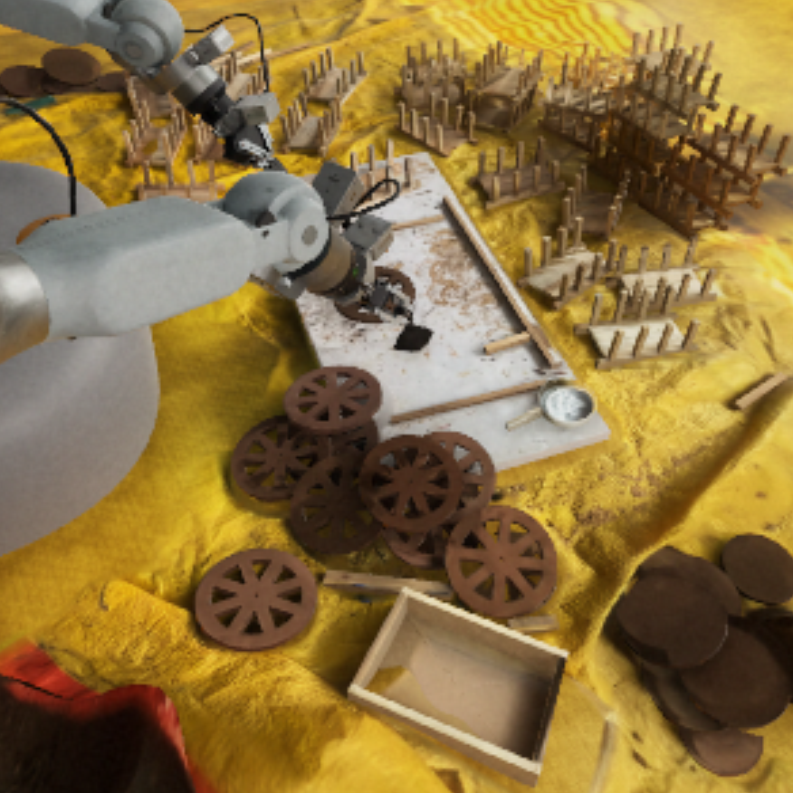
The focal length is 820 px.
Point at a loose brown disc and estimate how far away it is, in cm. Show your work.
Pixel: (761, 664)
Edge pixels: (709, 716), (779, 638)
Size in the image = sqrt((779 - 709)**2 + (716 - 638)**2) = 105 px
True size ~ 11.6 cm
Depth = focal length * true size / size in the image = 820 * 11.6 / 105 = 90.6 cm
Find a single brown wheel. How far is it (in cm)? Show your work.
Pixel: (251, 598)
Edge pixels: (196, 600), (317, 600)
Size in the image = 317 - 196 = 121 px
True size ~ 13.1 cm
Depth = focal length * true size / size in the image = 820 * 13.1 / 121 = 88.8 cm
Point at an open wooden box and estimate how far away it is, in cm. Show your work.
Pixel: (495, 680)
Edge pixels: (377, 636), (551, 720)
Size in the image = sqrt((551 - 377)**2 + (720 - 636)**2) = 193 px
True size ~ 19.3 cm
Depth = focal length * true size / size in the image = 820 * 19.3 / 193 = 82.0 cm
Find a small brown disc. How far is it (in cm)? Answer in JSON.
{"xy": [769, 577], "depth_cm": 97.1}
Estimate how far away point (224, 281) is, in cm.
68.0
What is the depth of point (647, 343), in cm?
122.9
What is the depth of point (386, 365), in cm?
117.8
